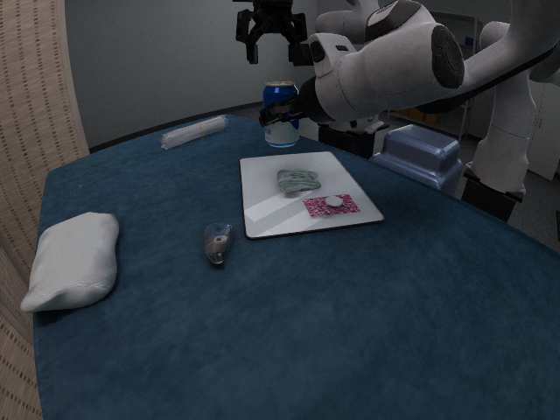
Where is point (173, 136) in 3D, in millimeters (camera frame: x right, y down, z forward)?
(-308, -214, 718)

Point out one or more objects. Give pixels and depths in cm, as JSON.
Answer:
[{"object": "white board", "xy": [263, 198], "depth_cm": 47.4}, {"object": "pink card", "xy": [319, 209], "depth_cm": 43.5}, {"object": "correction tape dispenser", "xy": [214, 244], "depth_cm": 35.7}, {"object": "plastic-wrapped roll", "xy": [171, 139], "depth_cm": 71.5}]

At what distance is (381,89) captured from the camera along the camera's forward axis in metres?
0.251

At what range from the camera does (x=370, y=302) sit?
28.6cm

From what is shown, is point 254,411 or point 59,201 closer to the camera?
point 254,411

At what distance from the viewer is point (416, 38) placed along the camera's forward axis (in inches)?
7.79

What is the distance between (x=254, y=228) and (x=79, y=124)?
2.850ft

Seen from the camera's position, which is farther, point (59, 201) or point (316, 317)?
point (59, 201)

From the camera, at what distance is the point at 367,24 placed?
0.266 metres

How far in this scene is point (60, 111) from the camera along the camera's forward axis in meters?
0.693

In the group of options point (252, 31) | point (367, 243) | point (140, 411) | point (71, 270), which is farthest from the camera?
point (252, 31)

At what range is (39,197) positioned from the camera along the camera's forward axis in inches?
28.45

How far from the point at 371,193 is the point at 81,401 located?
53.9 cm

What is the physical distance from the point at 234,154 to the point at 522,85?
2.321ft

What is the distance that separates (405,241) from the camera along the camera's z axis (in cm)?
37.1

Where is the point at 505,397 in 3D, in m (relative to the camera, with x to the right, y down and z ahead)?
(0.230, 0.191, 0.156)

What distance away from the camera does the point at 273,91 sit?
0.433 meters

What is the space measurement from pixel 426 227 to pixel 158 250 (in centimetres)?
42.1
